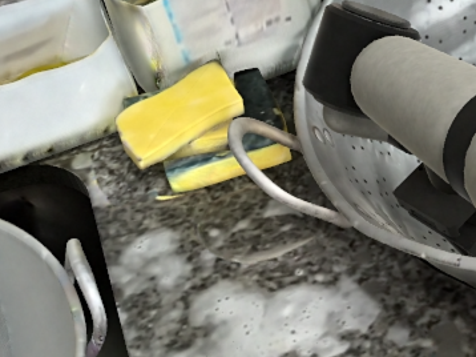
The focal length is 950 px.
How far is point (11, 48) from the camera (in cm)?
90.4
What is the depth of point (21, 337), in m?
0.88
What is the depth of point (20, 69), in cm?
92.2
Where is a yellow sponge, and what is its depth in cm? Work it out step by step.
Position in the image: (140, 133)
Edges: (123, 145), (231, 83)
Span in the image = √((231 - 123)² + (145 - 83)²) = 125 px
Actual span ≈ 10.5 cm
Depth = focal length × actual span / span in the image = 950 × 10.5 / 125 = 79.8 cm
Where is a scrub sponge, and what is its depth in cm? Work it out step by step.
Position in the image: (209, 161)
Edges: (201, 153), (207, 184)
Span in the image = √((207 - 201)² + (184 - 153)²) = 32 px
Actual span ≈ 2.7 cm
Depth = focal length × actual span / span in the image = 950 × 2.7 / 32 = 80.2 cm
